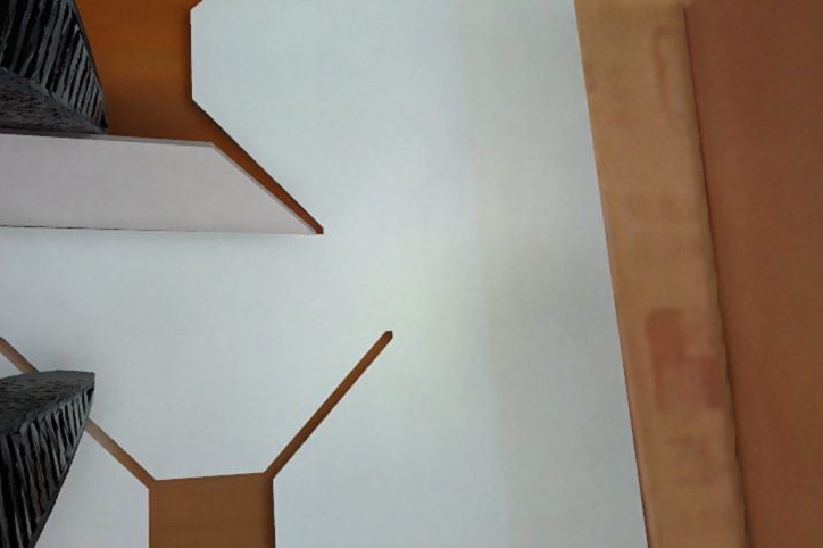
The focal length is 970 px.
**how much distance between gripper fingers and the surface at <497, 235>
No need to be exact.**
about 10 cm

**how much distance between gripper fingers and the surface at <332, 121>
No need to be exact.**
about 7 cm

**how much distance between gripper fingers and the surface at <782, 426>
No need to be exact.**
about 17 cm

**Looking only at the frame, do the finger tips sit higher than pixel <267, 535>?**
yes

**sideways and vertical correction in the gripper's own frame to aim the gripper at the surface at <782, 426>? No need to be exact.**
15 cm to the right, 4 cm down

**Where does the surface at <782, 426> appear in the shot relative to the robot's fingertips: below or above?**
below

